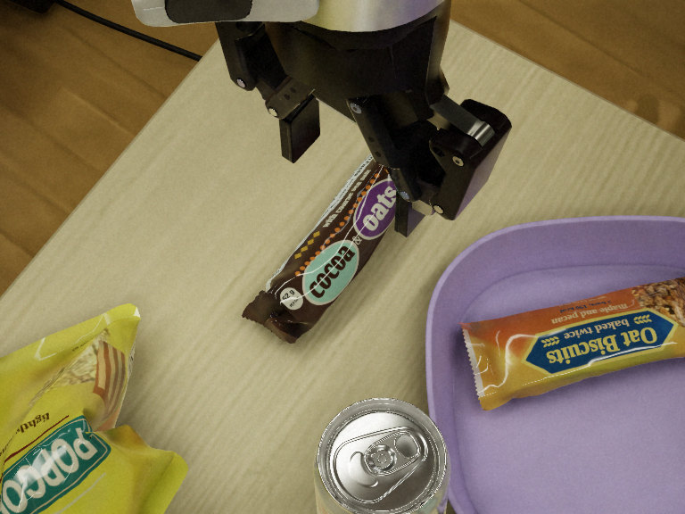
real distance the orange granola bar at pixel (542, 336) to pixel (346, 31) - 23.3 centimetres
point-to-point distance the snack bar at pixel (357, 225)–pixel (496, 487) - 14.6 centimetres
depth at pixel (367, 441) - 66.0 centimetres
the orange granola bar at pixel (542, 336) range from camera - 76.1 centimetres
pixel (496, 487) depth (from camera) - 75.2 centimetres
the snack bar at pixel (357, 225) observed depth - 78.9 centimetres
